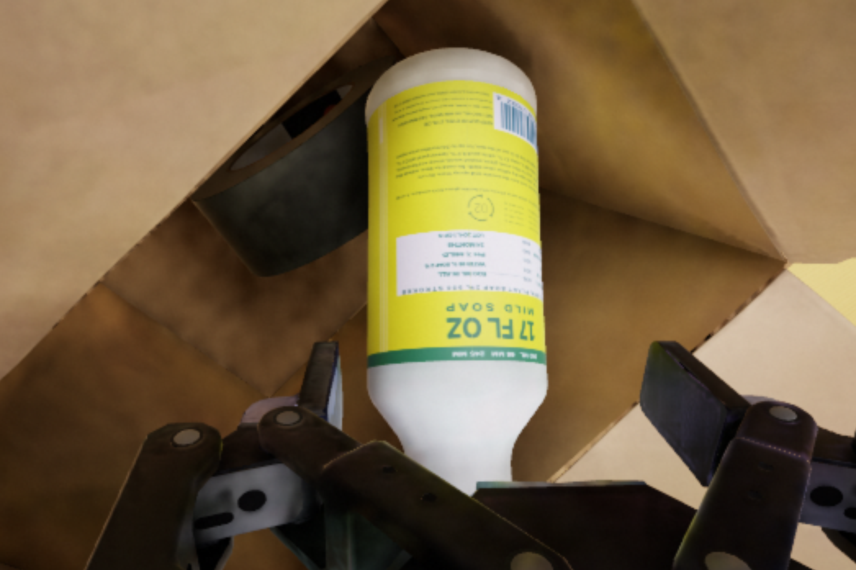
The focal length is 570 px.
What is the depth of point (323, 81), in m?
0.349
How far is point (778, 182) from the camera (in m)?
0.176
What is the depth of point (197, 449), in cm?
10.4
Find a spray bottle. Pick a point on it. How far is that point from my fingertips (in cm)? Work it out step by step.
Where the fingertips would meet: at (486, 350), depth: about 17.3 cm
Spray bottle: at (473, 298), depth: about 18.9 cm
Ahead = object depth - fingertip depth = 18.9 - 17.3 = 1.6 cm
Right of the fingertips: about -0.1 cm
Down from the fingertips: about -1.6 cm
Distance = sqrt(ahead^2 + right^2 + down^2) = sqrt(1.6^2 + (-0.1)^2 + (-1.6)^2) = 2.3 cm
